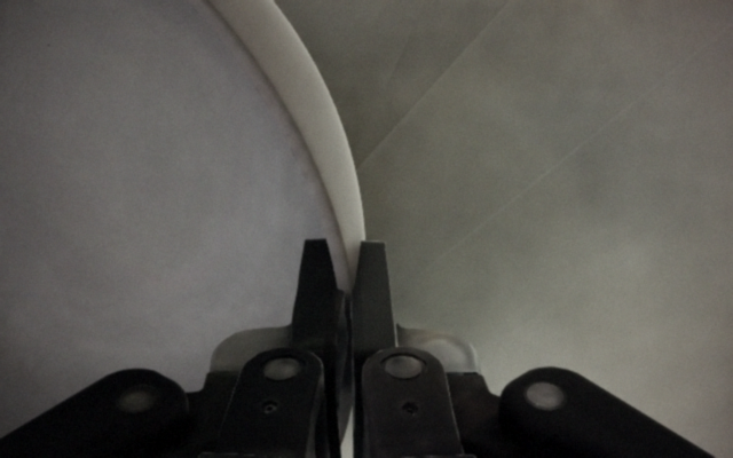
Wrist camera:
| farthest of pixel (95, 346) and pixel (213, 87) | pixel (95, 346) |
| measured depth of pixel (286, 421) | 10.9 centimetres |
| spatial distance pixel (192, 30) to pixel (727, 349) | 22.6 centimetres |
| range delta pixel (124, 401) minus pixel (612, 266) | -19.3 centimetres |
